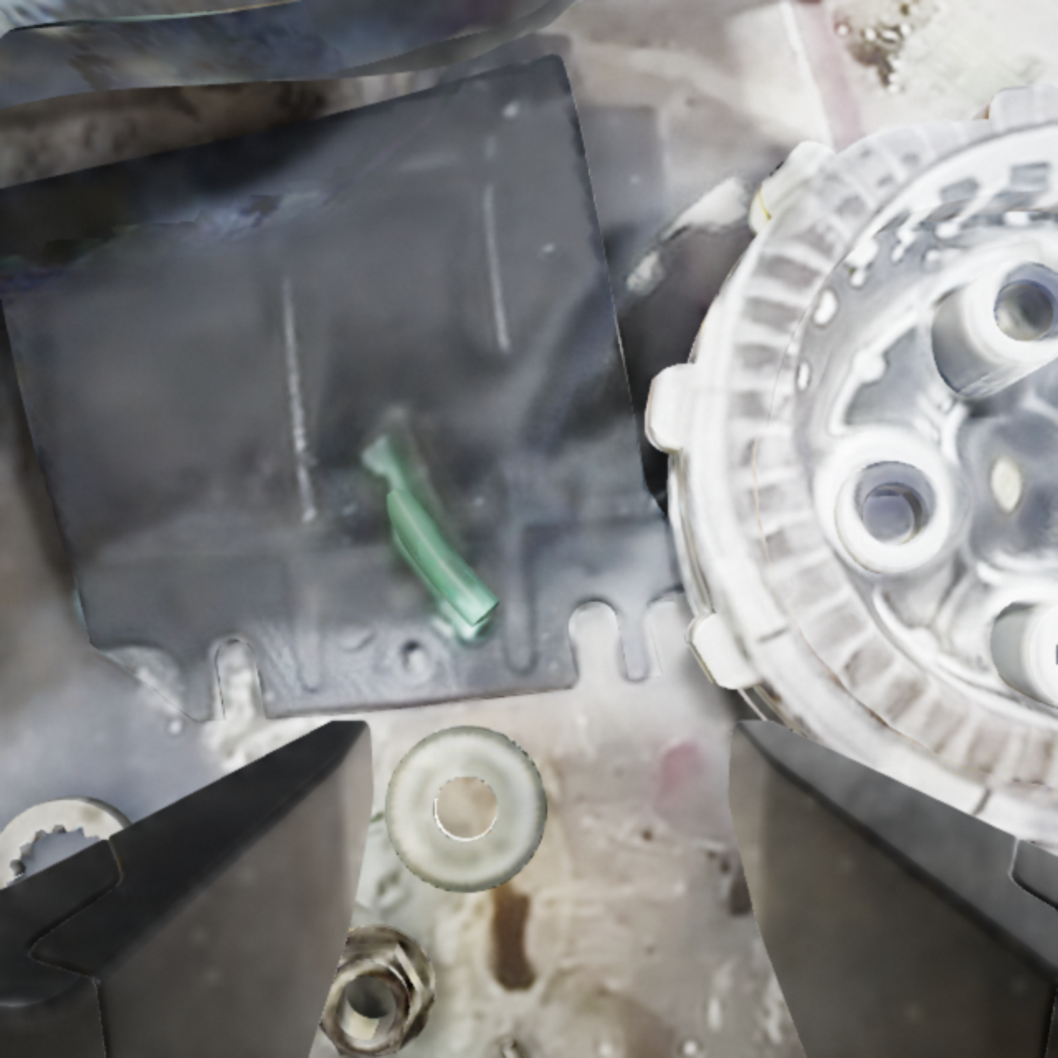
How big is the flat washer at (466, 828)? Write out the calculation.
True size ≈ 2.9 cm
Opposite edges: (466, 726), (466, 892)
Size in the image = 892 - 726 = 166 px
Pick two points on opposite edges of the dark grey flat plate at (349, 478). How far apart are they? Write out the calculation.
True size ≈ 11.0 cm
Opposite edges: (271, 129), (401, 708)
Size in the image = sqrt((401 - 271)^2 + (708 - 129)^2) = 593 px
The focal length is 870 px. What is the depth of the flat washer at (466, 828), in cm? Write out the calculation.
Depth = focal length * true size / size in the image = 870 * 2.9 / 166 = 15.2 cm
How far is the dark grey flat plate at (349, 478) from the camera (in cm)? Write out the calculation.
Depth = focal length * true size / size in the image = 870 * 11.0 / 593 = 16.1 cm
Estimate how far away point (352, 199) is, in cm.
16.0
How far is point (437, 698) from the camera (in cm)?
15.9
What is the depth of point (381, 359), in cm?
15.6
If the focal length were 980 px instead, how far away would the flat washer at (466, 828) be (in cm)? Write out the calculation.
Depth = focal length * true size / size in the image = 980 * 2.9 / 166 = 17.1 cm
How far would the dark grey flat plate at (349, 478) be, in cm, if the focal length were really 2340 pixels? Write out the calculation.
Depth = focal length * true size / size in the image = 2340 * 11.0 / 593 = 43.4 cm
